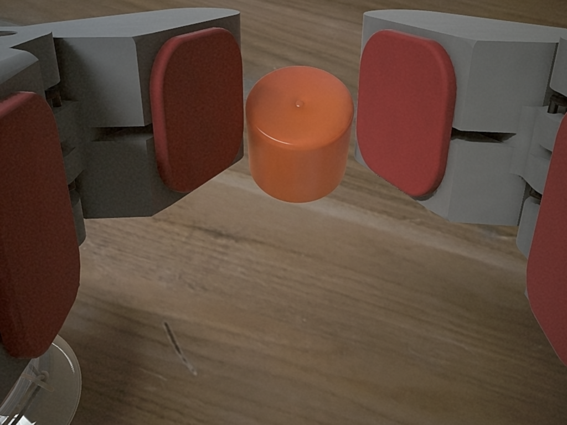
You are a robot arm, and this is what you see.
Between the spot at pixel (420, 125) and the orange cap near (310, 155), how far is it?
Around 0.033 meters

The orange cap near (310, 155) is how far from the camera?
Around 0.133 meters

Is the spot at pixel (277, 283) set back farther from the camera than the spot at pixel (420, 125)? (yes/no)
Yes

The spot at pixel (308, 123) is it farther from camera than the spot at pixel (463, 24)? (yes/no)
Yes

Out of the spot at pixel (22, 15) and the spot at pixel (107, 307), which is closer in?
The spot at pixel (107, 307)

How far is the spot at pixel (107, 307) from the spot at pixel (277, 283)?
Around 0.106 meters

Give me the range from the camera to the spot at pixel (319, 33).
Around 0.456 meters

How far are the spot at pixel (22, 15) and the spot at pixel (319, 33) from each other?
Around 0.249 meters

